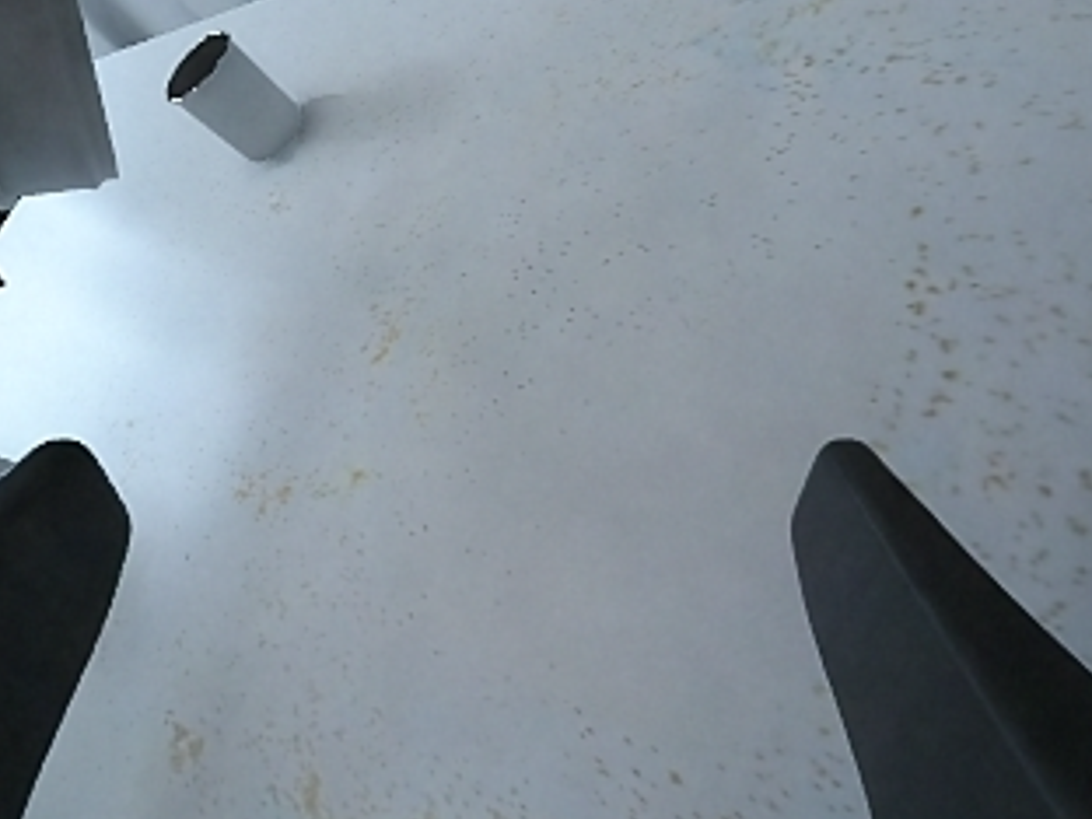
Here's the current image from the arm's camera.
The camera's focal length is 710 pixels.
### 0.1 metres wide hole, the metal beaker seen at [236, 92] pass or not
yes

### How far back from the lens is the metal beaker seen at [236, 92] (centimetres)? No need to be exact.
54 centimetres from the camera.

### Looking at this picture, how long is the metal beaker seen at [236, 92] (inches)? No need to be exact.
Around 4 inches long.

